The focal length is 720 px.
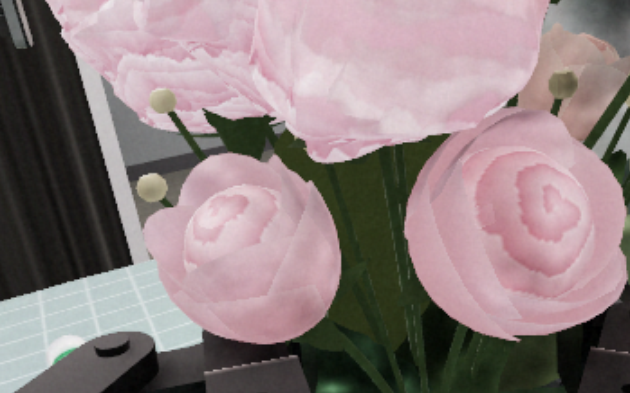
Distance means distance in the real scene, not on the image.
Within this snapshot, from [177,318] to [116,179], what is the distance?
3.224 feet

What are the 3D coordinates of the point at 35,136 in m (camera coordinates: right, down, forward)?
(-0.558, -0.120, 1.553)

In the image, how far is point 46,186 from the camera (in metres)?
1.581

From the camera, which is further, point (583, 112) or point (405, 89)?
point (583, 112)

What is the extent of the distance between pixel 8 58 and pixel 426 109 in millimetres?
1572

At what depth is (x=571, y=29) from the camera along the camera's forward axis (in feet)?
1.594

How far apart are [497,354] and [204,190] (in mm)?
69

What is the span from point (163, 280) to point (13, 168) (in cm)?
153.1

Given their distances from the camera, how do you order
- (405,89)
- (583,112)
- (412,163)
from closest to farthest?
1. (405,89)
2. (583,112)
3. (412,163)

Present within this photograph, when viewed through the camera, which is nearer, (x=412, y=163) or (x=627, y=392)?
(x=627, y=392)

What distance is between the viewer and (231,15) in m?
0.081

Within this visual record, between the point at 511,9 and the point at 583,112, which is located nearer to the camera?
the point at 511,9

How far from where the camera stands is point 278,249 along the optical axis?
0.320ft

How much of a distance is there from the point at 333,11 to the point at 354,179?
0.089 metres

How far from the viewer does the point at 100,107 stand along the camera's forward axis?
1631mm

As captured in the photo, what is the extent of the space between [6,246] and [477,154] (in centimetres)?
158.0

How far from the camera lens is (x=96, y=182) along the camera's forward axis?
1.664 m

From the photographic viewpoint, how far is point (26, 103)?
153.2 centimetres

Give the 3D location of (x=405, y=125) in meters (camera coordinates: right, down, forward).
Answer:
(0.008, -0.006, 0.064)

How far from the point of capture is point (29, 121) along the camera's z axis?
1.541 m

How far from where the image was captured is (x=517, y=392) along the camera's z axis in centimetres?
13.6

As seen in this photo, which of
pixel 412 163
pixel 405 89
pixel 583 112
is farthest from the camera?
pixel 412 163

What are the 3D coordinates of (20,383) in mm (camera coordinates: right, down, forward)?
(-265, 171, 691)
